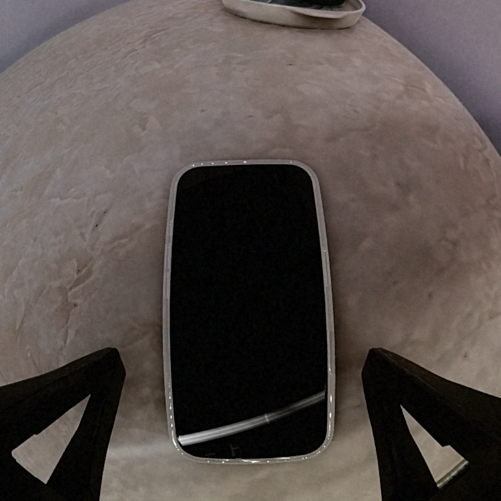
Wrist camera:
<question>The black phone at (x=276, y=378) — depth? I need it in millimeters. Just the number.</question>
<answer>99</answer>
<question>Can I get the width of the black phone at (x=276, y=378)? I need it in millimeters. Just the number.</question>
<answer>69</answer>
